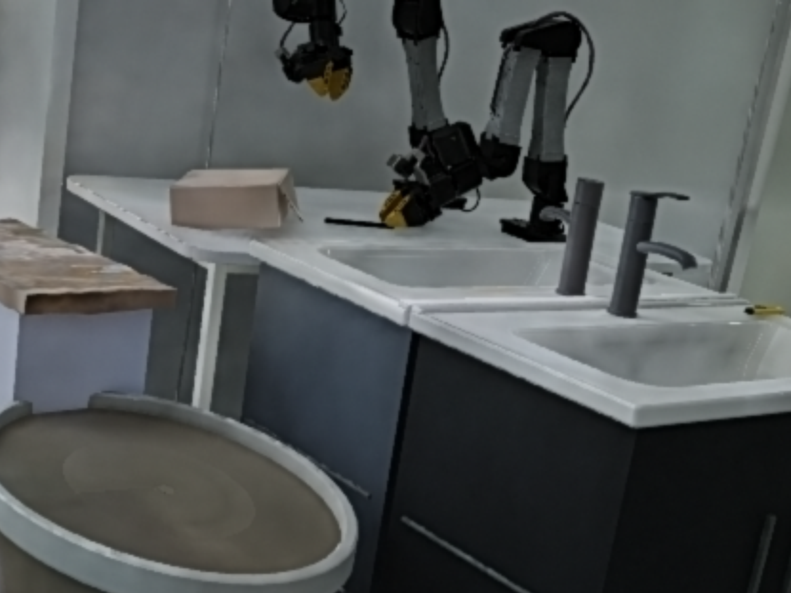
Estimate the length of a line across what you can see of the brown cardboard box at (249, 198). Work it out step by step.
Actual size ≈ 22.4 cm
Edges: (169, 200), (297, 198)
Apparent size = √((297 − 169)² + (200 − 198)²) = 128 px
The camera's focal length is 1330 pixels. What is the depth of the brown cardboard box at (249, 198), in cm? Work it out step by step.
Distance = focal length × actual size ÷ apparent size = 1330 × 22.4 ÷ 128 = 232.7 cm
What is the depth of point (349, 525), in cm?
167.5
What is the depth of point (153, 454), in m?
1.865
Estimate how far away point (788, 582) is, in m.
1.791
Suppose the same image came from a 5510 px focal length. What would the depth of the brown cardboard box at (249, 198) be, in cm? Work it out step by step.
Distance = focal length × actual size ÷ apparent size = 5510 × 22.4 ÷ 128 = 964.2 cm
